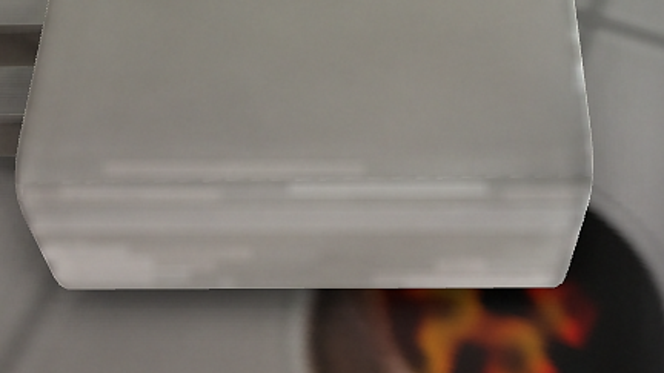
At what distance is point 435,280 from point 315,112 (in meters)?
0.03

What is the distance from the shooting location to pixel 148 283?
0.13 meters

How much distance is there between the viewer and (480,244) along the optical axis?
0.397 feet

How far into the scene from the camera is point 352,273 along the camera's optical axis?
127mm

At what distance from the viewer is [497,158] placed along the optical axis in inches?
4.43

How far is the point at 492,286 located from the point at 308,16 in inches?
1.44

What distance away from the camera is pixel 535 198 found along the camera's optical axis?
11.4 cm

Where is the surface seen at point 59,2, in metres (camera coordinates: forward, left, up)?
(0.125, 0.029, 0.020)

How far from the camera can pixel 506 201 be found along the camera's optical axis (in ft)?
0.37

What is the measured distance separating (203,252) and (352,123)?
2.2cm

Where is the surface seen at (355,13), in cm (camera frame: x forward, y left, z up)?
(12.2, -0.3, 1.8)

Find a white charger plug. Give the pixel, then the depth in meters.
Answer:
(179,158), 0.114 meters

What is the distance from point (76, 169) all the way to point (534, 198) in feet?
0.15

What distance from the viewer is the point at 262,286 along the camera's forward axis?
0.427 feet

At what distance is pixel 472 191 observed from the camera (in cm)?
11.3
